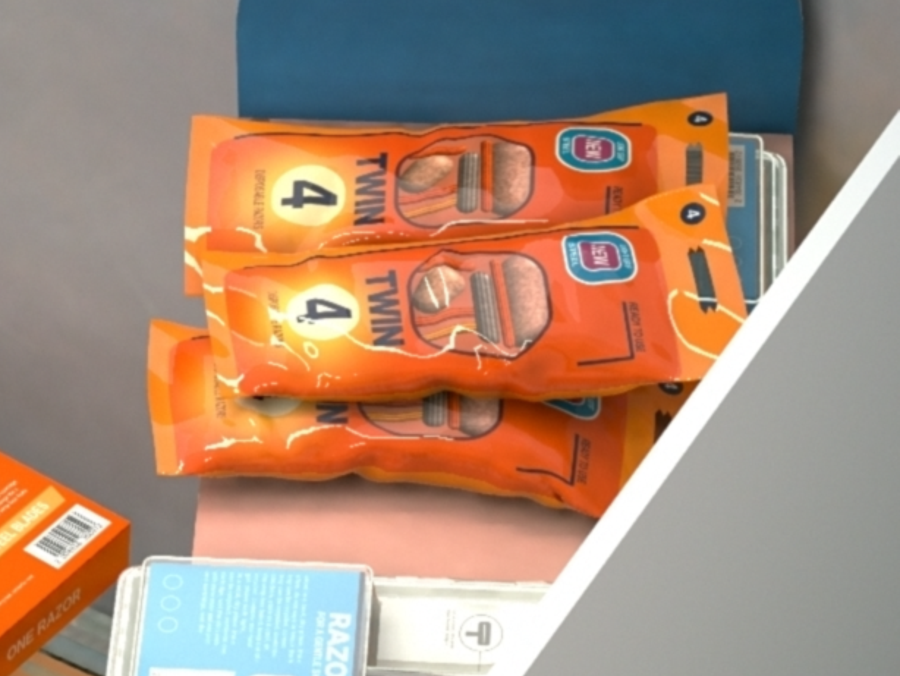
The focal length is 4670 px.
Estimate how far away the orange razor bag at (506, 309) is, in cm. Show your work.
Real size ≈ 17.5 cm
Opposite edges: (212, 349), (738, 278)
Size in pixels = √((738 − 212)² + (349 − 278)²) = 531 px
Distance = focal length × real size / size in pixels = 4670 × 17.5 / 531 = 153.9 cm
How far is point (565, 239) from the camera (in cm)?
155.1
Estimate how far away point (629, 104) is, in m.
1.660
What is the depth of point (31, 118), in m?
1.911
